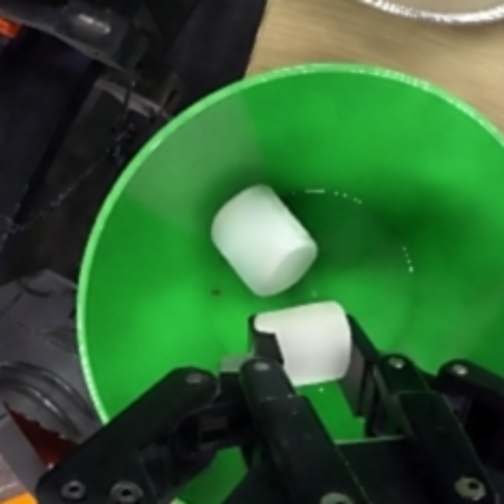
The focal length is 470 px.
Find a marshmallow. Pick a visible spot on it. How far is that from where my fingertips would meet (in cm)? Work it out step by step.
Where the fingertips would meet: at (299, 338), depth ≈ 17.2 cm
Marshmallow: at (321, 355), depth ≈ 14.8 cm
Forward = object depth − fingertip depth = 14.8 − 17.2 = -2.4 cm
Right of the fingertips ≈ 0.4 cm
Down from the fingertips ≈ 0.3 cm
Straight-line distance = √(forward² + right² + down²) = √((-2.4)² + 0.4² + 0.3²) = 2.5 cm
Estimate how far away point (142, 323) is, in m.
0.17
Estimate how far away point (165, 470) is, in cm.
10.3
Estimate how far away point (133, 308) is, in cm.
16.1
